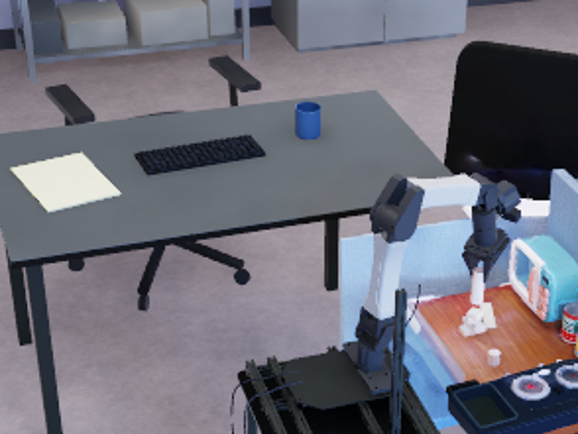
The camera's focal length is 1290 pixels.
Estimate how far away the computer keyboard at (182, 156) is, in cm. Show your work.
Real span ≈ 35.3 cm
Opposite edges: (140, 164), (257, 144)
Apparent span = √((257 − 140)² + (164 − 144)²) = 119 px
Distance = focal length × real span / apparent span = 1290 × 35.3 / 119 = 382.7 cm
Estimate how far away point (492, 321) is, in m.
3.235
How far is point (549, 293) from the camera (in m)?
3.186
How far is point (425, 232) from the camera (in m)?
3.418
